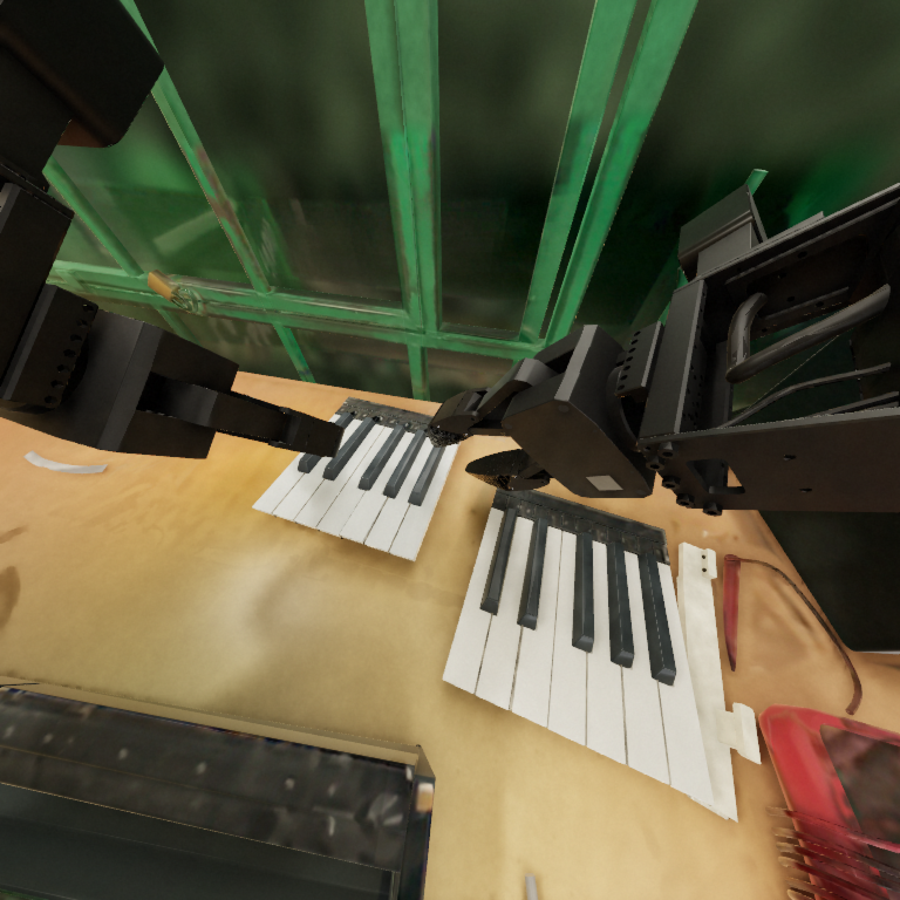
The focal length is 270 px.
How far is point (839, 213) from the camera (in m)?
0.094
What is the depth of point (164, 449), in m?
0.125
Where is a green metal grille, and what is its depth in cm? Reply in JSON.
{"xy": [407, 90], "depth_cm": 22.7}
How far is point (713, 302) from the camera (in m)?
0.128
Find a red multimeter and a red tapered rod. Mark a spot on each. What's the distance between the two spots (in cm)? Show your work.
Red multimeter: at (850, 762), depth ~ 16.0 cm
Red tapered rod: at (733, 568), depth ~ 25.4 cm
Offset across the image ~ 7.7 cm
Depth offset = 25.4 - 16.0 = 9.4 cm
Total distance = sqrt(offset across the image**2 + depth offset**2) = sqrt(7.7**2 + 9.4**2) = 12.2 cm
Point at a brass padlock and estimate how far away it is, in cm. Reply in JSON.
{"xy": [161, 283], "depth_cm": 40.8}
